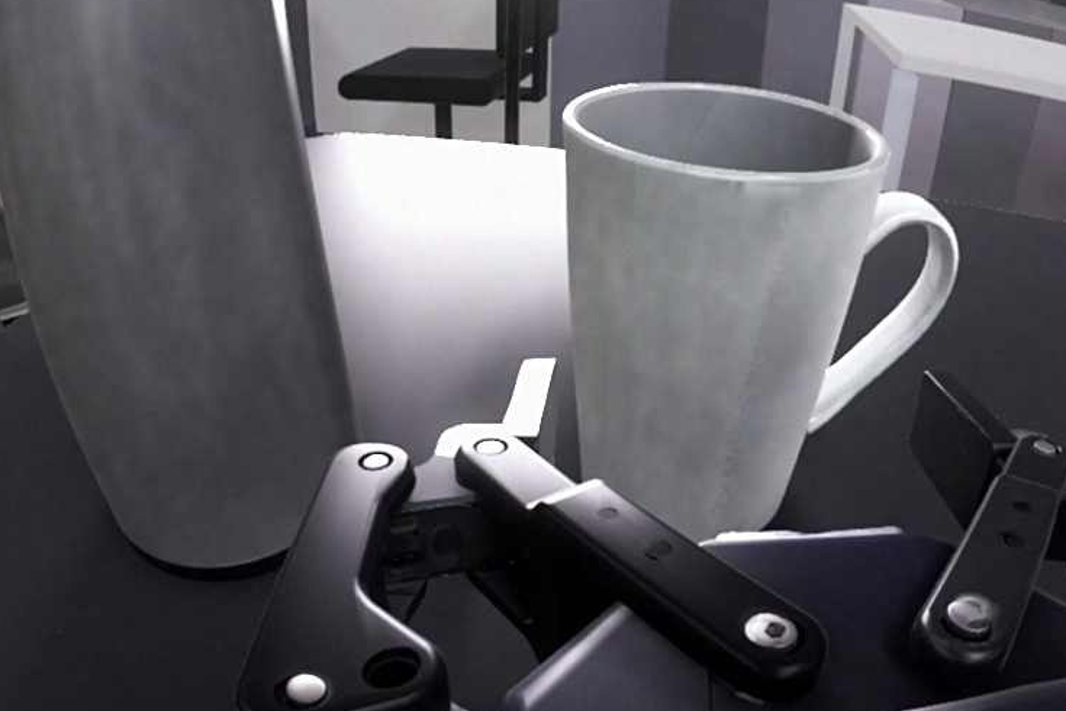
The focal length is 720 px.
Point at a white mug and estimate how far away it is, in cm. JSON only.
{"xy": [747, 298], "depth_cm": 16.0}
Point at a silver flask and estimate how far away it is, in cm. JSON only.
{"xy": [242, 383], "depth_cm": 16.4}
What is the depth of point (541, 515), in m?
0.092
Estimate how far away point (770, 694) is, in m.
0.066
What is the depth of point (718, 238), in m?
0.152
